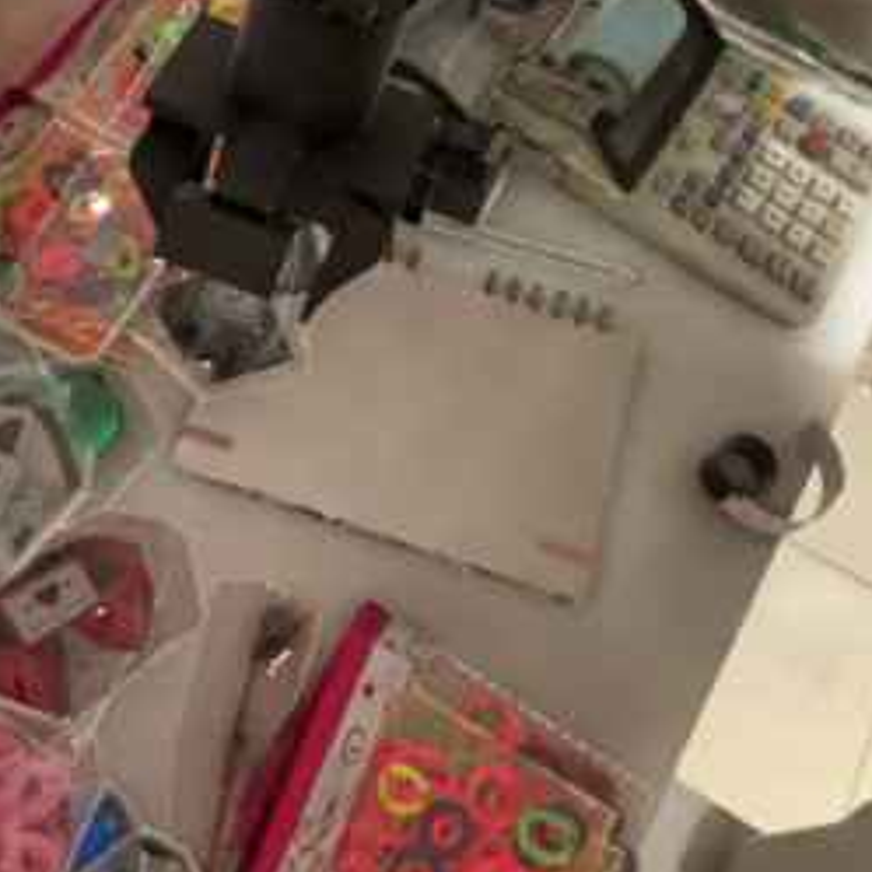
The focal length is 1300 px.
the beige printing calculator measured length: 8.3 inches
